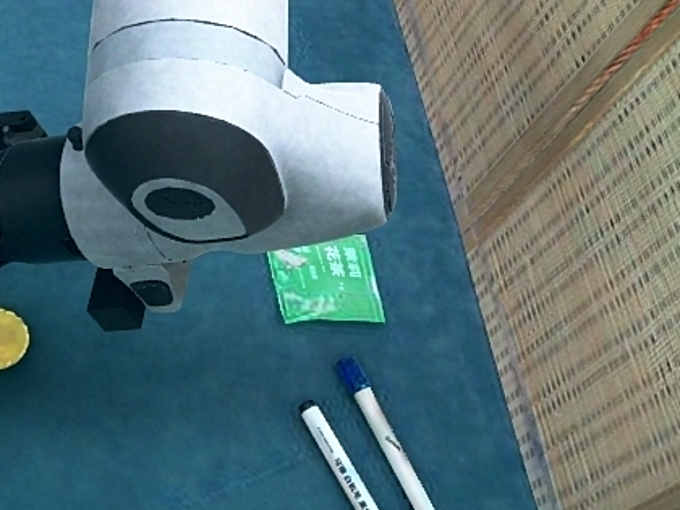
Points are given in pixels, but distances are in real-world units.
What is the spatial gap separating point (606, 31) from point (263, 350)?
67.9cm

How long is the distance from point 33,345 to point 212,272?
0.554 feet

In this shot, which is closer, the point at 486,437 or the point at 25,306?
the point at 25,306

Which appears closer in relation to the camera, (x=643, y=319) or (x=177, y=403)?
(x=177, y=403)

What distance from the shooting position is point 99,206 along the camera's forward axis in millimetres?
558

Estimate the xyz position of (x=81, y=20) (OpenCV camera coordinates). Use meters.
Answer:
(-0.243, -0.222, 0.978)

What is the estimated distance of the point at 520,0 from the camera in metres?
1.500

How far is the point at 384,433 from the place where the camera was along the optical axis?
860 millimetres

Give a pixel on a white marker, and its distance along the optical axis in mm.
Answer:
(389, 442), 857 mm

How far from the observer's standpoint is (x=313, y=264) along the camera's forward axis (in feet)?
3.043

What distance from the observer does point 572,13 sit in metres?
1.374

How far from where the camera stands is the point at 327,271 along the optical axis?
3.050 feet

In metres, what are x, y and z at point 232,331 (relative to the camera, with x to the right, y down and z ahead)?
(-0.089, 0.063, 0.869)

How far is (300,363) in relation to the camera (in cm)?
87.9

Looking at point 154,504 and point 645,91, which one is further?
point 645,91

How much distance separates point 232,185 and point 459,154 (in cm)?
116.8

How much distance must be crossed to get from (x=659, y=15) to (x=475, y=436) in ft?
1.906

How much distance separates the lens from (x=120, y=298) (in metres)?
0.625
